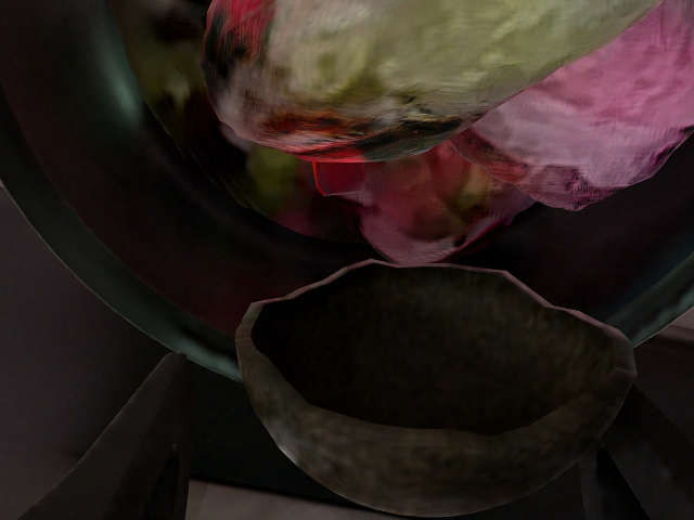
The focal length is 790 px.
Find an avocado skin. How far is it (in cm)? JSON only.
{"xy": [458, 395], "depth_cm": 15.0}
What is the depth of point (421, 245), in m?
0.31
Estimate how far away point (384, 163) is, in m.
0.29
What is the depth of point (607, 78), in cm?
21.7
